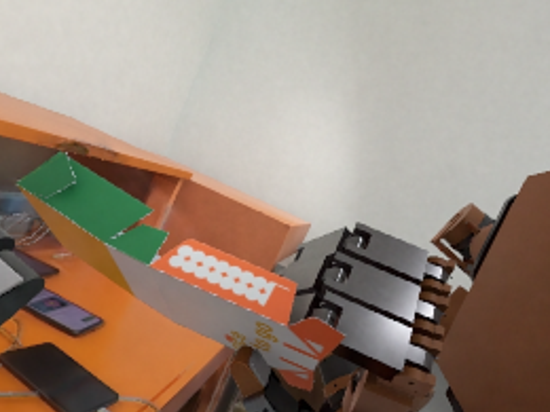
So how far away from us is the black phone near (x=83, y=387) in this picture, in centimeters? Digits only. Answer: 53.3
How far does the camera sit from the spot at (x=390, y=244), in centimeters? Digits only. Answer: 29.1
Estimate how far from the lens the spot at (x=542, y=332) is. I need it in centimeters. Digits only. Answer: 30.0
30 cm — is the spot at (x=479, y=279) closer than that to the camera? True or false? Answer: false
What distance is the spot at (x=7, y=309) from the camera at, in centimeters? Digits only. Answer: 22.0
